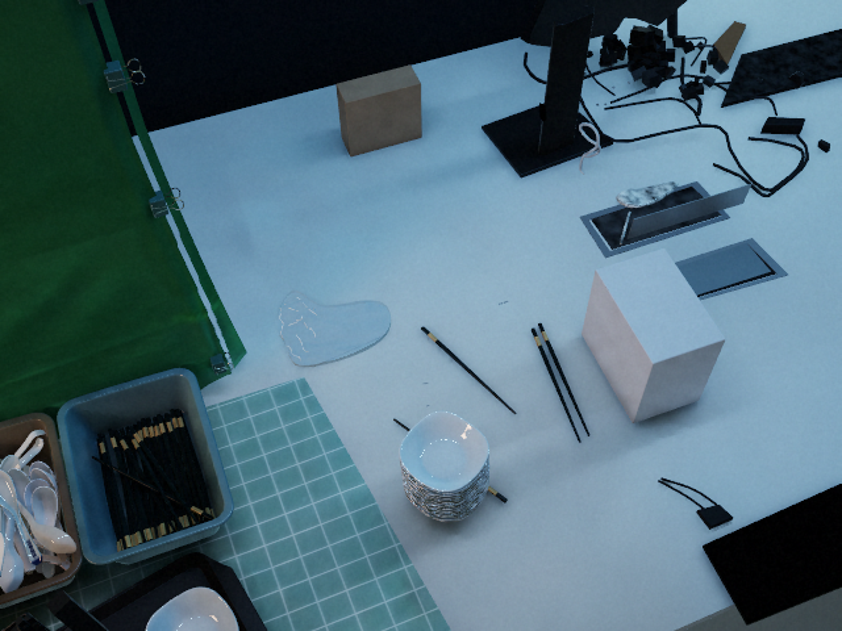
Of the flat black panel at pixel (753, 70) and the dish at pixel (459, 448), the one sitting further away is the flat black panel.
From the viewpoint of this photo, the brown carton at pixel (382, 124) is 6.6 feet away.
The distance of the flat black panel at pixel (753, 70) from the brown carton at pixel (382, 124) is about 2.8 feet.
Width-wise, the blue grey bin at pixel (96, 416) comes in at 0.8 feet.
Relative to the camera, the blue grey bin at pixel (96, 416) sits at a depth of 5.4 feet.
